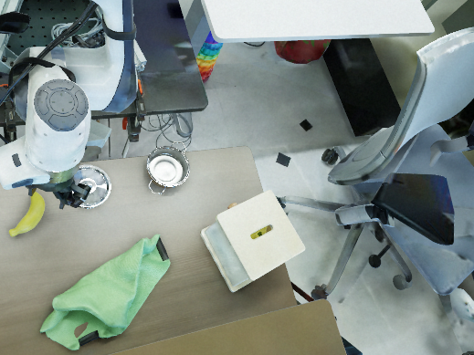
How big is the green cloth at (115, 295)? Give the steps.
Physical size ≈ 26.7 cm
Opposite edges: (50, 339), (169, 260)
Size in the image = √((169 − 50)² + (339 − 260)²) = 143 px
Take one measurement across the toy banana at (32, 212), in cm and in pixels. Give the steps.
Physical size ≈ 8.1 cm
Opposite edges: (19, 233), (42, 197)
Size in the image = √((42 − 19)² + (233 − 197)²) = 43 px
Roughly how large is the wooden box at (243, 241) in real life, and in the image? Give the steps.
Physical size ≈ 18.4 cm
Opposite edges: (213, 259), (286, 216)
Size in the image = √((286 − 213)² + (259 − 216)²) = 85 px
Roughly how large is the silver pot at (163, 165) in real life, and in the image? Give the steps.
Physical size ≈ 10.0 cm
Opposite edges: (148, 174), (188, 160)
Size in the image = √((188 − 148)² + (174 − 160)²) = 42 px
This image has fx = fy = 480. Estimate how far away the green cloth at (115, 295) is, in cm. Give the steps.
Depth = focal length × physical size ÷ size in the image = 480 × 26.7 ÷ 143 = 89.6 cm
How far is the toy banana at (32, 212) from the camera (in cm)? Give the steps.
Depth = focal length × physical size ÷ size in the image = 480 × 8.1 ÷ 43 = 90.4 cm
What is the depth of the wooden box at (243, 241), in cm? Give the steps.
Depth = focal length × physical size ÷ size in the image = 480 × 18.4 ÷ 85 = 103.9 cm
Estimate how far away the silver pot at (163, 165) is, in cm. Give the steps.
Depth = focal length × physical size ÷ size in the image = 480 × 10.0 ÷ 42 = 114.3 cm
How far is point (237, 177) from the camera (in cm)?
116.7
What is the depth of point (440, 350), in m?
1.96
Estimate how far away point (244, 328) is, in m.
0.89
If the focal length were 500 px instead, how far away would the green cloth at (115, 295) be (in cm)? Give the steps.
Depth = focal length × physical size ÷ size in the image = 500 × 26.7 ÷ 143 = 93.4 cm
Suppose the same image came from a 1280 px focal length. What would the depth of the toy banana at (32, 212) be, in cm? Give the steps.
Depth = focal length × physical size ÷ size in the image = 1280 × 8.1 ÷ 43 = 241.1 cm
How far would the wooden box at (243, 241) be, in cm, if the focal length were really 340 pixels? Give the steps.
Depth = focal length × physical size ÷ size in the image = 340 × 18.4 ÷ 85 = 73.6 cm
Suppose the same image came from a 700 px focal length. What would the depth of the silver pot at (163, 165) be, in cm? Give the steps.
Depth = focal length × physical size ÷ size in the image = 700 × 10.0 ÷ 42 = 166.7 cm
